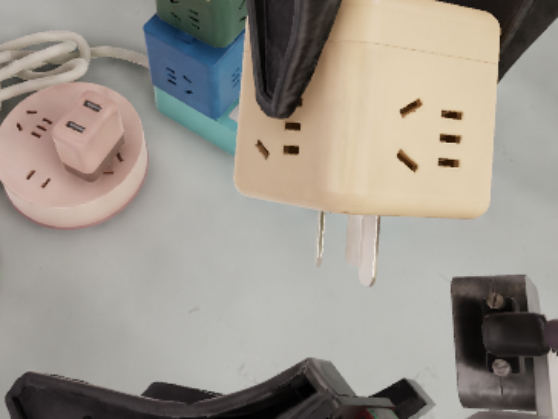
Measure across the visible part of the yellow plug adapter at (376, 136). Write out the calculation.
Actual size ≈ 7.1 cm
Opposite edges: (237, 126), (493, 146)
Apparent size = sqrt((493 - 237)^2 + (146 - 126)^2) = 257 px
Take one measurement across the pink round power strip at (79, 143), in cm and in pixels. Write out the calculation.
Actual size ≈ 10.4 cm
Opposite edges: (28, 219), (114, 92)
Apparent size = sqrt((114 - 28)^2 + (219 - 92)^2) = 153 px
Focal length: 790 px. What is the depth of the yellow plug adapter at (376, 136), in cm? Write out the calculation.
Distance = focal length * actual size / apparent size = 790 * 7.1 / 257 = 21.8 cm
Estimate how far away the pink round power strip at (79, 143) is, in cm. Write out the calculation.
Distance = focal length * actual size / apparent size = 790 * 10.4 / 153 = 53.7 cm
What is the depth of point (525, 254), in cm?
50.9
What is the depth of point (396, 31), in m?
0.202
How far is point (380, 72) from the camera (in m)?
0.199
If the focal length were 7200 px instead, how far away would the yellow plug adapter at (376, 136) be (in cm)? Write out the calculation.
Distance = focal length * actual size / apparent size = 7200 * 7.1 / 257 = 198.9 cm
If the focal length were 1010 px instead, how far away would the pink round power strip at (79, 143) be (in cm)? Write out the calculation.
Distance = focal length * actual size / apparent size = 1010 * 10.4 / 153 = 68.7 cm
